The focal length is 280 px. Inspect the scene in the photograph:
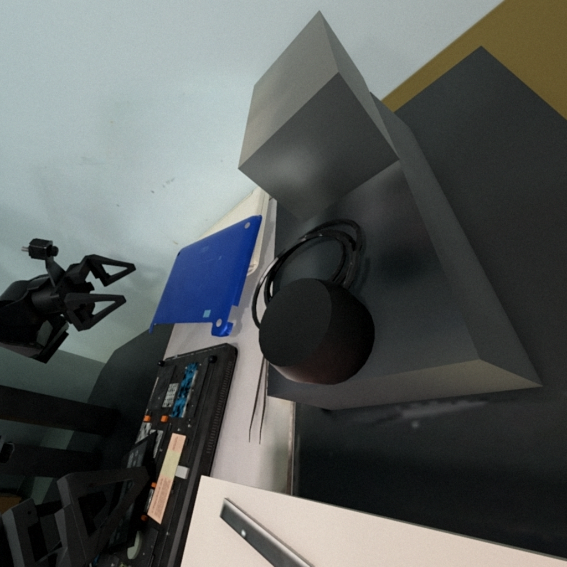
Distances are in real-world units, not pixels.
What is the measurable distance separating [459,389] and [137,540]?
1.052ft

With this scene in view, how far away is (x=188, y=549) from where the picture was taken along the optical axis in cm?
15.9

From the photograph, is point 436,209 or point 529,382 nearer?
point 529,382

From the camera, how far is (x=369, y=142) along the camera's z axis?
0.202 meters

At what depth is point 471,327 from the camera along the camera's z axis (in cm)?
13.2

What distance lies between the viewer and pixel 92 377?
145.2 centimetres

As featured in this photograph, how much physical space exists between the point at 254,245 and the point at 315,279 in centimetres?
22.9

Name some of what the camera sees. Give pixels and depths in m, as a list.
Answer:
- black round gadget (299, 324): 0.154 m
- dark grey strip (276, 551): 0.123 m
- blue bottom cover (195, 271): 0.464 m
- black cable (352, 267): 0.165 m
- grey box (284, 150): 0.207 m

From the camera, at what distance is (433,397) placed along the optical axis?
172mm

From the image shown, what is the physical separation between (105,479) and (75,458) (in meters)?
0.493

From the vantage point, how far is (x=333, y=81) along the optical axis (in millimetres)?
173

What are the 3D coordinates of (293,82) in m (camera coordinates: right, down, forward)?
(0.008, -0.158, 0.223)

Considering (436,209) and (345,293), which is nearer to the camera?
(345,293)

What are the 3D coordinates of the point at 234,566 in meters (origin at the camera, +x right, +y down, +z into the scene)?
(-0.023, 0.134, 0.135)

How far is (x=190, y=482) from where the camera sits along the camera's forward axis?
0.859ft

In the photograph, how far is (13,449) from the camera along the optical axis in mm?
270

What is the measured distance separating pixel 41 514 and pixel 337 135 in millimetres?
464

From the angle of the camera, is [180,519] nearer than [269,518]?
No
